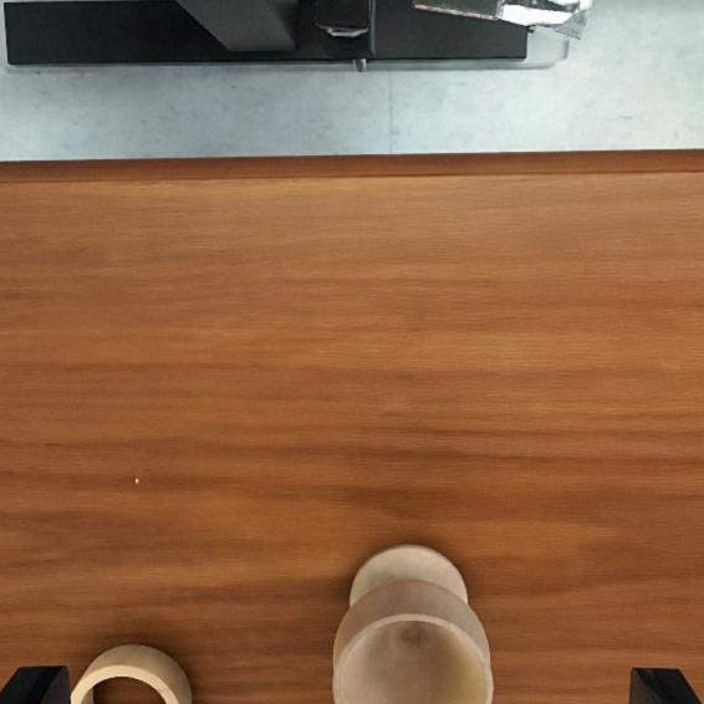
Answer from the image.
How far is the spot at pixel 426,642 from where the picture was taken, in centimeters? 26.9
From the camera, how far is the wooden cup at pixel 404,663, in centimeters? 26.9
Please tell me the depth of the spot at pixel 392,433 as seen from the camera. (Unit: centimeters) 28.8
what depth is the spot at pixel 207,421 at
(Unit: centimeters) 29.1
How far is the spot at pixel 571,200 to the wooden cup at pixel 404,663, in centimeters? 15.9
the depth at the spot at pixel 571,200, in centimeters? 27.3
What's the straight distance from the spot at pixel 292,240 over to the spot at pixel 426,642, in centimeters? 13.8
